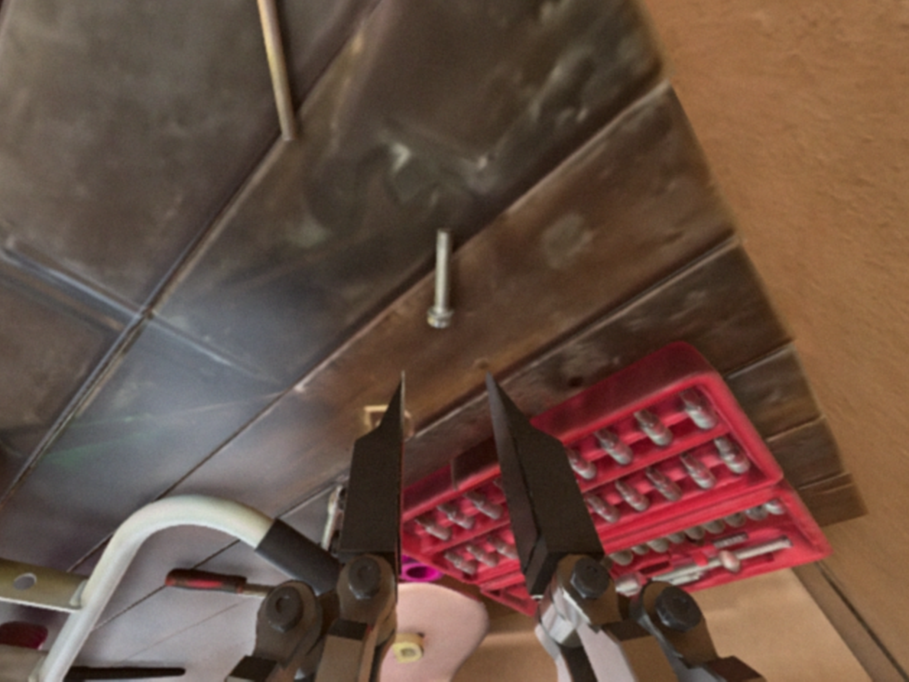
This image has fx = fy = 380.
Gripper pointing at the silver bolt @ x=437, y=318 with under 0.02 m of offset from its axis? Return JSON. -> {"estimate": true}
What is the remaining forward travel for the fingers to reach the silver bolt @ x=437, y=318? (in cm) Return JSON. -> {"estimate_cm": 4.8}
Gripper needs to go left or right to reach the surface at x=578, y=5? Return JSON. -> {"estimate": "right"}
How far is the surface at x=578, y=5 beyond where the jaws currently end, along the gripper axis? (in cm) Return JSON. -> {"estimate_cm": 5.7}
